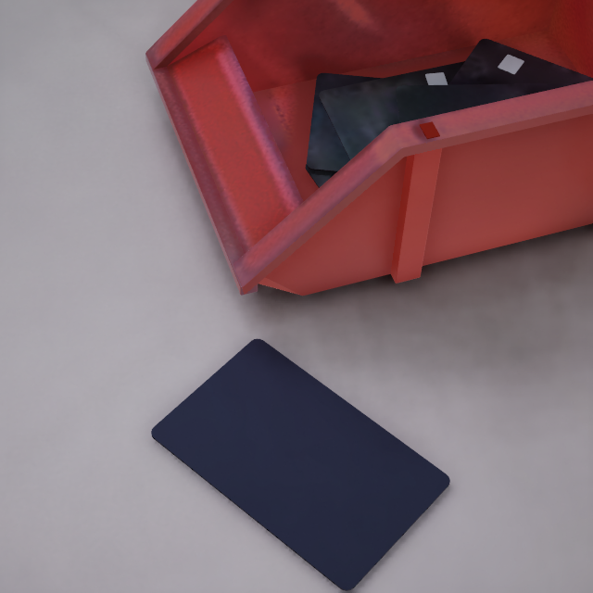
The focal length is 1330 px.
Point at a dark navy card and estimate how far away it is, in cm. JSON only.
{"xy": [290, 420], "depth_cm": 44.4}
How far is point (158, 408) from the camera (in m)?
0.448
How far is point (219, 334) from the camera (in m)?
0.468
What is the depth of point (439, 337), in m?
0.470
